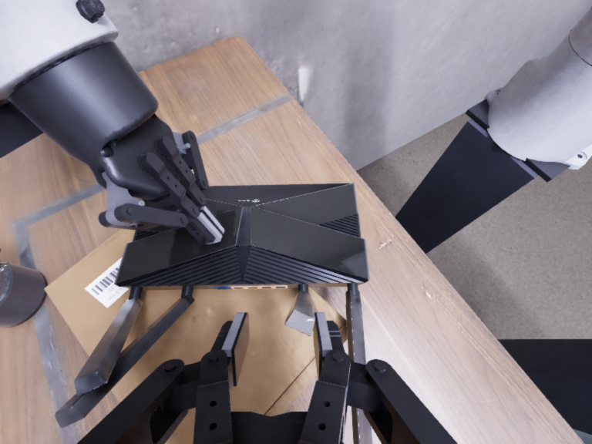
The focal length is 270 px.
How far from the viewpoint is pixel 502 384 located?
1.027 ft

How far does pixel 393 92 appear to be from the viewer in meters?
1.051

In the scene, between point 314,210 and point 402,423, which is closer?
point 402,423

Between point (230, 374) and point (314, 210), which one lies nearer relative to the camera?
point (230, 374)

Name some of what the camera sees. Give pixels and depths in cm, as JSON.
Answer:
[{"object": "black router", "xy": [306, 226], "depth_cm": 30.0}]

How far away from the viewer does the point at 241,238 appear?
29.2 cm

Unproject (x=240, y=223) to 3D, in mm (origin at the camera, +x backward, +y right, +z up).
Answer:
(-301, -61, -2)

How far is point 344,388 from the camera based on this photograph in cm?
10.6

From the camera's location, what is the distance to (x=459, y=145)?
51.1 centimetres

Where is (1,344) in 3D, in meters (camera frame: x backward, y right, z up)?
(-0.340, -0.370, -0.154)

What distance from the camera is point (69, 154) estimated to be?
0.186 m

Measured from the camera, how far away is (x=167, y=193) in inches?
8.94

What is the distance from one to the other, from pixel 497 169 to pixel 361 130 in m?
0.750

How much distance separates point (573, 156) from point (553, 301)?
3.705 feet

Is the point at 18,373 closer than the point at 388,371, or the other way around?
the point at 388,371

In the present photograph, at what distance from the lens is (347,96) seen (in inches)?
36.55

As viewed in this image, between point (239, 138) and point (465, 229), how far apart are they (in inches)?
50.10

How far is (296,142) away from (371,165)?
3.654 feet
